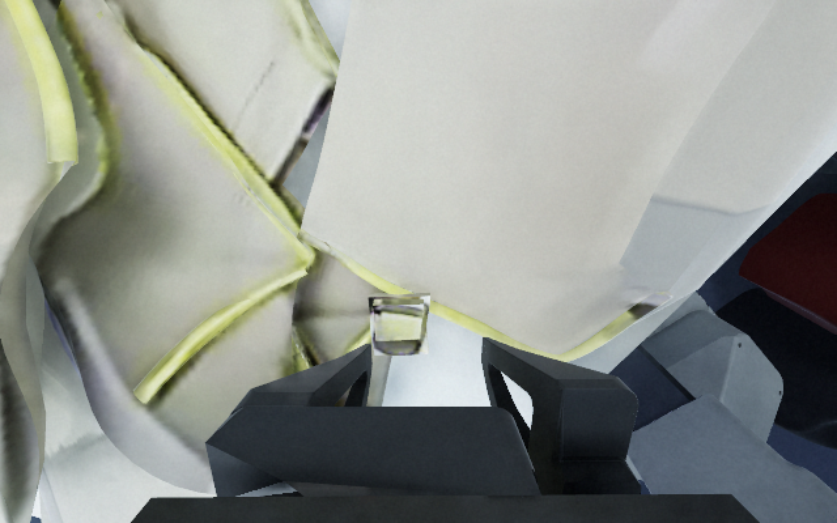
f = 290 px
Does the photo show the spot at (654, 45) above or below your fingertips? above
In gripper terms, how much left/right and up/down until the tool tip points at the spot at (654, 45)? 9.8 centimetres to the right / 14.3 centimetres up
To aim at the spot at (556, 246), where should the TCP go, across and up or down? 7.0 centimetres to the right / 5.2 centimetres up
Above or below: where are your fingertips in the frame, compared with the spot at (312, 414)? above
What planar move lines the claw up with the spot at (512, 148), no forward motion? 4.5 centimetres to the right / 10.2 centimetres up
